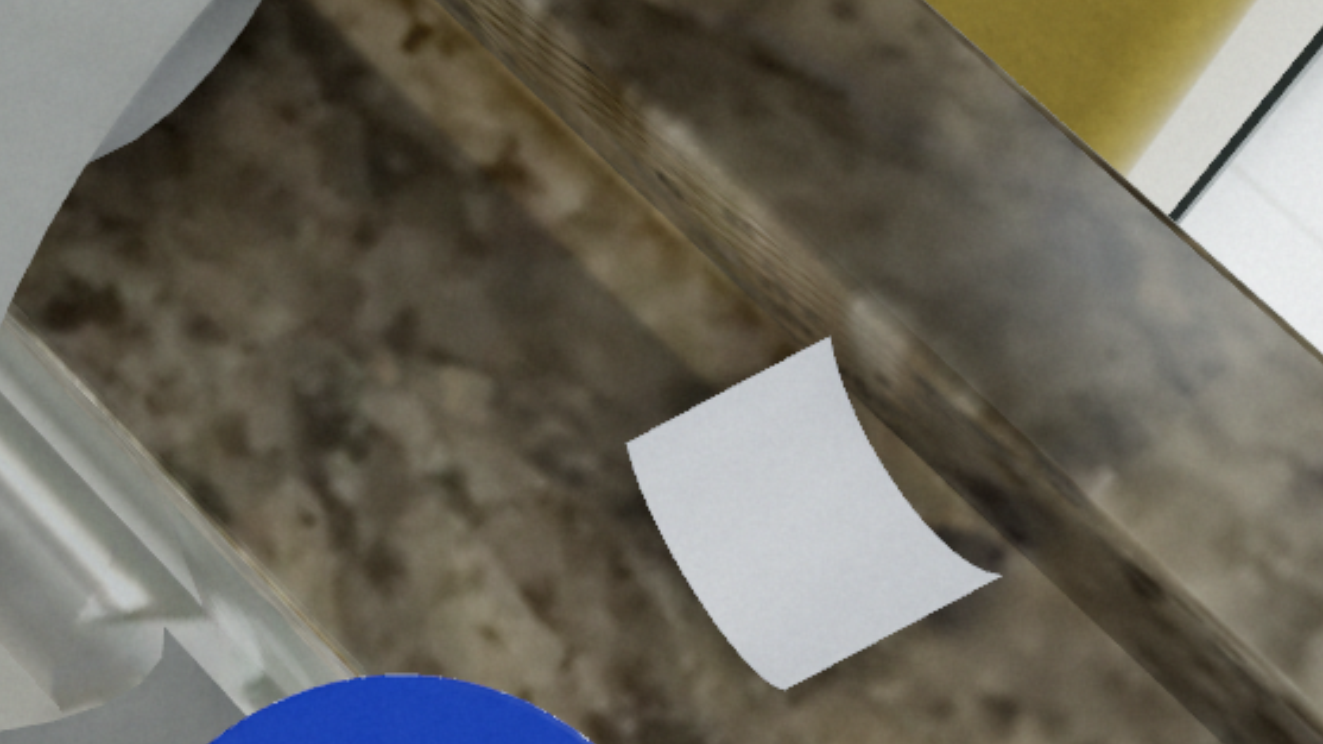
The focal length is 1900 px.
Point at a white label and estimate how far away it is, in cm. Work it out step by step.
Position in the image: (782, 571)
Opposite edges: (738, 382), (875, 641)
Size in the image = √((875 - 738)² + (641 - 382)²) = 293 px
True size ≈ 3.9 cm
Distance from the camera = focal length × true size / size in the image = 1900 × 3.9 / 293 = 25.3 cm
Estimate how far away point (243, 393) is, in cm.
26.9
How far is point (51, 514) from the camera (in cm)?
42.5
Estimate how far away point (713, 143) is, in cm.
25.4
